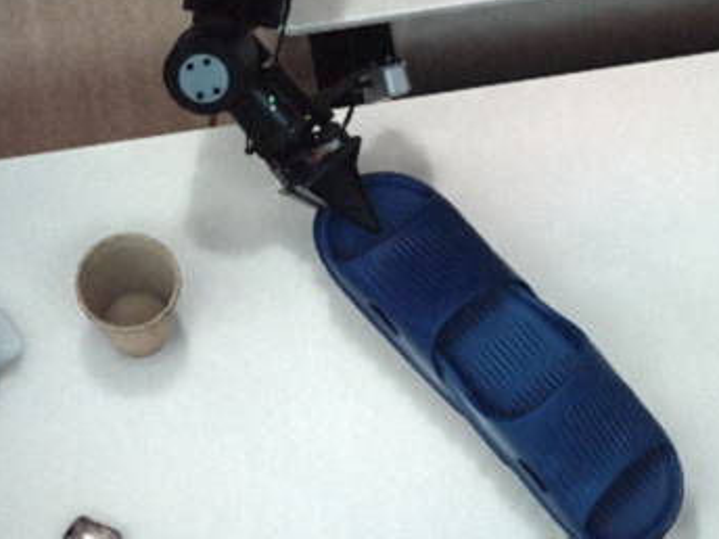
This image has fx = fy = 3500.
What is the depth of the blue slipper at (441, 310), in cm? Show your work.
True span: about 10.8 cm
Opposite edges: (399, 350), (499, 256)
Apparent span = sqrt((499 - 399)^2 + (350 - 256)^2) = 137 px
Depth = focal length * true span / apparent span = 3500 * 10.8 / 137 = 275.9 cm
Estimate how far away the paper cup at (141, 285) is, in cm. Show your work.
True span: about 8.0 cm
Opposite edges: (95, 323), (175, 258)
Apparent span = sqrt((175 - 95)^2 + (323 - 258)^2) = 103 px
Depth = focal length * true span / apparent span = 3500 * 8.0 / 103 = 271.8 cm
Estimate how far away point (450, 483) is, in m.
2.76
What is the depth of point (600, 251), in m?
2.84
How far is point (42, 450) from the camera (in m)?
2.76
